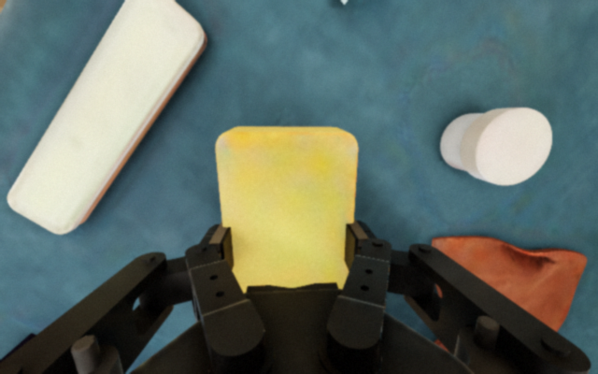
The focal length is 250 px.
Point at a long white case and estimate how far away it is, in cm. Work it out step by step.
Pixel: (102, 118)
Edges: (42, 226), (177, 3)
Size in pixels = sqrt((177 - 42)^2 + (226 - 3)^2) = 261 px
Physical size: about 19.8 cm
Depth = focal length * physical size / size in pixels = 250 * 19.8 / 261 = 19.0 cm
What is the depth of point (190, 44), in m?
0.17
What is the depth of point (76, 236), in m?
0.23
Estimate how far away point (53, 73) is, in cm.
19.3
